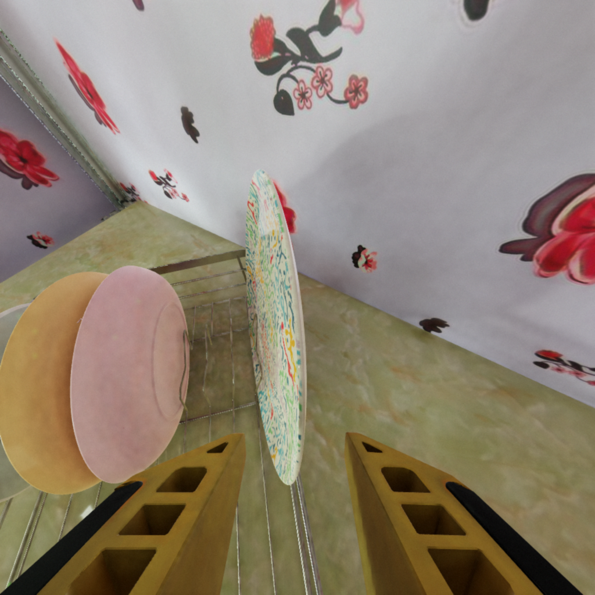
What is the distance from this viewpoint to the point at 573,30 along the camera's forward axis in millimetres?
108

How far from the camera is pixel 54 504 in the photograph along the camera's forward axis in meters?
0.24

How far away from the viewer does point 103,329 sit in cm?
13.9

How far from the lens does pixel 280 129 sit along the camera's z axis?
23.0 centimetres

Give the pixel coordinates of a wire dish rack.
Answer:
(192, 419)

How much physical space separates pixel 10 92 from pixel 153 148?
35.6 cm

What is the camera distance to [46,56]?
0.37 meters

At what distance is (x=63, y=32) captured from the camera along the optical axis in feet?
1.00

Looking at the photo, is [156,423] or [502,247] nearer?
[156,423]

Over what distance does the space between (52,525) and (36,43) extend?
0.72 metres

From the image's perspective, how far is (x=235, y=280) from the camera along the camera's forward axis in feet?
1.36

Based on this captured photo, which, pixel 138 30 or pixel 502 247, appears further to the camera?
pixel 138 30

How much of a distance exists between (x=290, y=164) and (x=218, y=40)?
4.81 inches

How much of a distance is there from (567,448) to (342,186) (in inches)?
15.69

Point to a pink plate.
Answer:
(105, 365)

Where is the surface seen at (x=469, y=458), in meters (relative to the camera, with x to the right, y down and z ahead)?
(0.199, 0.187, 0.241)

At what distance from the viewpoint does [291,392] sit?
0.444 feet

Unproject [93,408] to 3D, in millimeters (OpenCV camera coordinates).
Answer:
(-126, 68, 128)

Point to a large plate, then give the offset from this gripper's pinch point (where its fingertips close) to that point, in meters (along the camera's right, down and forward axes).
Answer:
(287, 368), offset (-0.005, -0.012, 0.053)

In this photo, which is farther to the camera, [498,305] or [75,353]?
[498,305]
